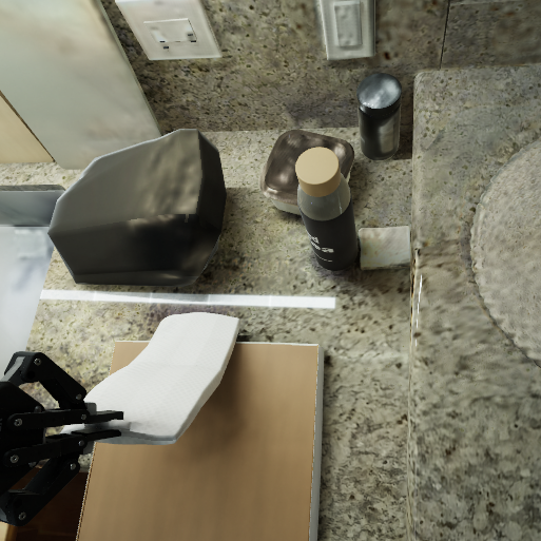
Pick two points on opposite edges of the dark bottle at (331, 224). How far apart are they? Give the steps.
Actual size ≈ 6.7 cm
Edges: (306, 231), (354, 218)
Size in pixels = √((354 - 306)² + (231 - 218)²) = 50 px
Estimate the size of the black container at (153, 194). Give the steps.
Actual size ≈ 22.4 cm
Edges: (137, 143), (137, 285)
Size in pixels = 285 - 143 = 142 px
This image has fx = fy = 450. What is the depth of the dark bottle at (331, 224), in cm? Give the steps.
Depth = focal length × actual size / size in pixels = 450 × 6.7 / 50 = 60.3 cm
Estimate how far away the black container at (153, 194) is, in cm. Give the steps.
Depth = focal length × actual size / size in pixels = 450 × 22.4 / 142 = 71.0 cm
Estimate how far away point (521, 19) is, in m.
0.590
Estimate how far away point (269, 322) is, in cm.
71.4
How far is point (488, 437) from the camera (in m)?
0.508
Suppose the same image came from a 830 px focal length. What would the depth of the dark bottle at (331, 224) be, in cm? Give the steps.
Depth = focal length × actual size / size in pixels = 830 × 6.7 / 50 = 111.2 cm
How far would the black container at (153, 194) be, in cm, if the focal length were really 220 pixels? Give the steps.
Depth = focal length × actual size / size in pixels = 220 × 22.4 / 142 = 34.7 cm
